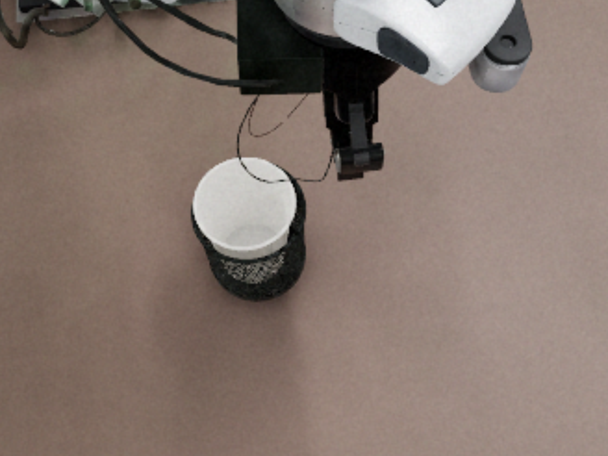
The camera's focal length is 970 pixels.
Measured from the camera, the black mesh pen holder near (x=225, y=280) is 834 millimeters away.
In this image, the depth of the surface at (x=230, y=382) is roughly 799 millimeters.
The straight-line distance between the black mesh pen holder near (x=225, y=280) and the surface at (x=312, y=169) is 131 millimeters.
The distance of the surface at (x=230, y=382) from the surface at (x=71, y=82) is about 335 millimeters.
